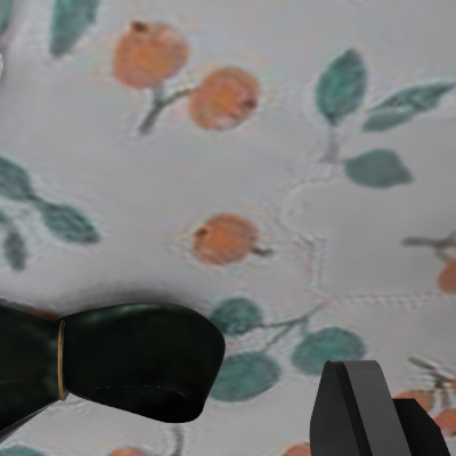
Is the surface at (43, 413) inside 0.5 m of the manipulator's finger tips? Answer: yes
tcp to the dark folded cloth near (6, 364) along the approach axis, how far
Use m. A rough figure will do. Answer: 0.12 m
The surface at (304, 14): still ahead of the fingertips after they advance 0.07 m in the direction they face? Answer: yes
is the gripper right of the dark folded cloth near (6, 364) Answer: yes
